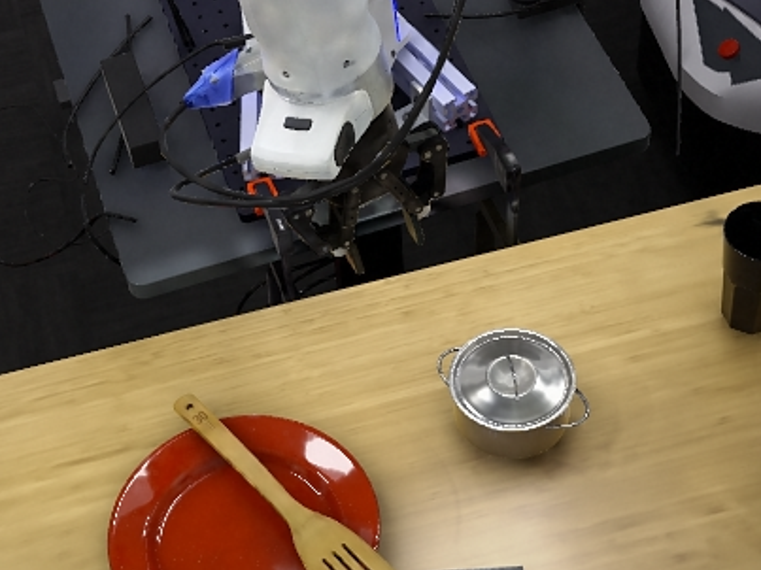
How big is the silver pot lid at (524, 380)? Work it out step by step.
Physical span ≈ 12.1 cm
Opposite edges: (447, 380), (575, 380)
Span in the image = 575 - 447 = 128 px
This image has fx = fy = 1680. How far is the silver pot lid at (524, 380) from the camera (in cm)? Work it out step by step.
Distance from the camera = focal length × physical span / span in the image = 1680 × 12.1 / 128 = 158.8 cm
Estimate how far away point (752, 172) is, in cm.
257.7
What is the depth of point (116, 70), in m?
1.932
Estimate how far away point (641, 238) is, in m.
1.771
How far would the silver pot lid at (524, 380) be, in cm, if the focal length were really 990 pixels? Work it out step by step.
Distance from the camera = focal length × physical span / span in the image = 990 × 12.1 / 128 = 93.6 cm
